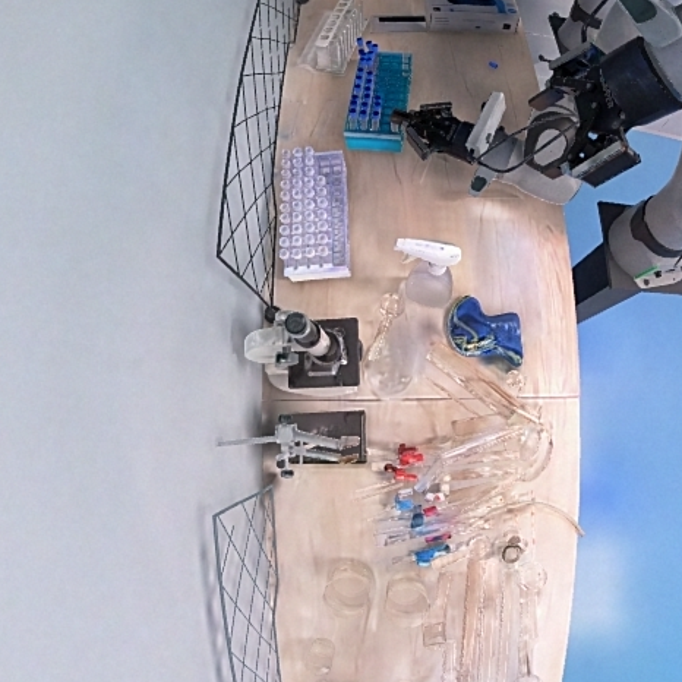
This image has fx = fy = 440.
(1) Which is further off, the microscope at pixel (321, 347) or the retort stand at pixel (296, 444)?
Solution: retort stand
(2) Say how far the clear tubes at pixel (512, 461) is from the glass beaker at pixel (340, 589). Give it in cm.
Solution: 40.0
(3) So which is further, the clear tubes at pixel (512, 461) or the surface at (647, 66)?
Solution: clear tubes at pixel (512, 461)
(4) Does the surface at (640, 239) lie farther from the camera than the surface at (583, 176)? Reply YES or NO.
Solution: YES
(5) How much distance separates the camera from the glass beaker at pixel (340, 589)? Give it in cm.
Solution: 72.9
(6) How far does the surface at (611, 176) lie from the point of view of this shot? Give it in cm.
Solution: 33.2
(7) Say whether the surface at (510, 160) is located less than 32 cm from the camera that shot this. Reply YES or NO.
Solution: NO
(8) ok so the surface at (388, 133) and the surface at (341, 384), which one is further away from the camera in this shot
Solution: surface at (388, 133)
